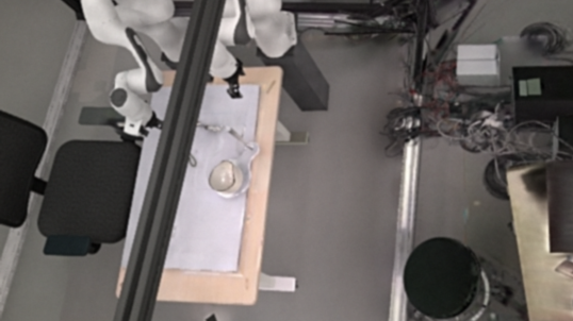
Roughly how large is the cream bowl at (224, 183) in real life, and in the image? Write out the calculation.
Physical size ≈ 13.6 cm
Opposite edges: (217, 191), (235, 164)
Apparent size = √((235 - 217)² + (191 - 164)²) = 32 px
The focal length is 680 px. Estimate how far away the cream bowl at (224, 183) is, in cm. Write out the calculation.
Depth = focal length × physical size / apparent size = 680 × 13.6 / 32 = 289.0 cm
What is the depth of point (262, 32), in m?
2.771
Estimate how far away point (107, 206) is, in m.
3.088
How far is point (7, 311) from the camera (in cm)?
349.2
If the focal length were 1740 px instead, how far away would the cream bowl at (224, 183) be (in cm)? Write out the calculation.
Depth = focal length × physical size / apparent size = 1740 × 13.6 / 32 = 739.5 cm
